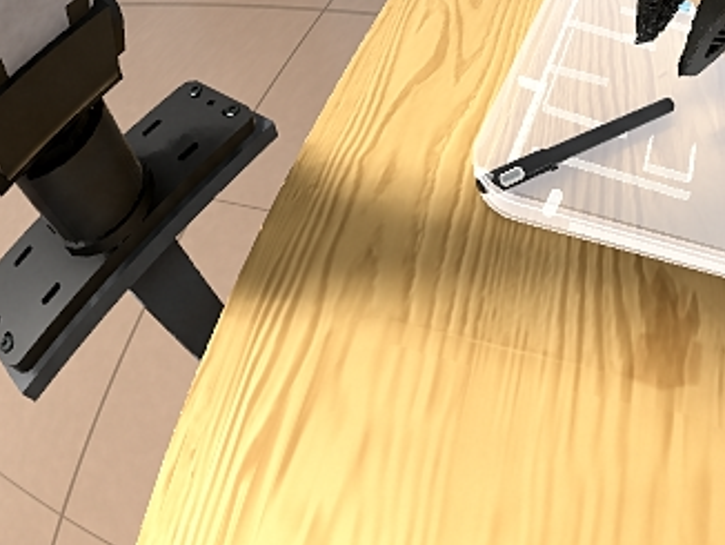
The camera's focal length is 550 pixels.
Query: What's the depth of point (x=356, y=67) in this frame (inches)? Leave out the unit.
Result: 13.6
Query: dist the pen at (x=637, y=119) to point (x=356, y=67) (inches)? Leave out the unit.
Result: 7.2
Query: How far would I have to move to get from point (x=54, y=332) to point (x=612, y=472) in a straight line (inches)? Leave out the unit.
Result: 10.7
